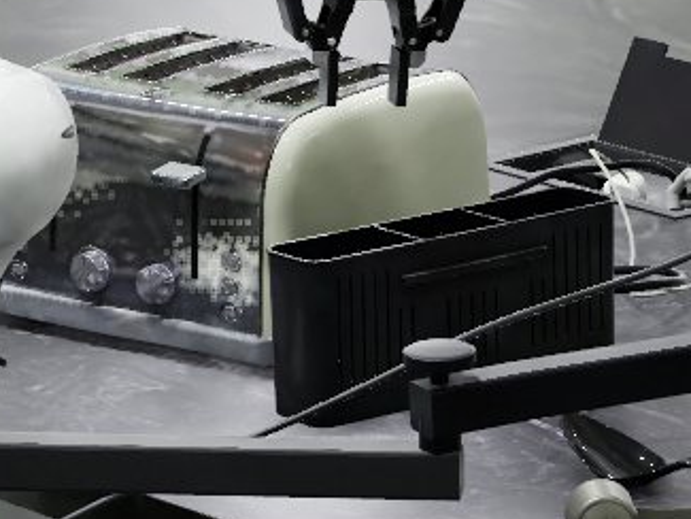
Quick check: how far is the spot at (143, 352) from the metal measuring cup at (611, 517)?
Roughly 1.8 ft in a straight line.
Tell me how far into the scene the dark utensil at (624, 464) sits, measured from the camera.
About 12.2 ft from the camera.
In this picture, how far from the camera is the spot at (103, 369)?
13.1 ft, roughly.
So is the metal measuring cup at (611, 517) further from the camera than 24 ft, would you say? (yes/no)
No
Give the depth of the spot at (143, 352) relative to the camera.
Maybe 13.2 ft.
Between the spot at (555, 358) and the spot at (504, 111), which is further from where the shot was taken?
The spot at (504, 111) lies farther out.
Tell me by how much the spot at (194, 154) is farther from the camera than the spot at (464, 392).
Around 3.2 ft, I think.
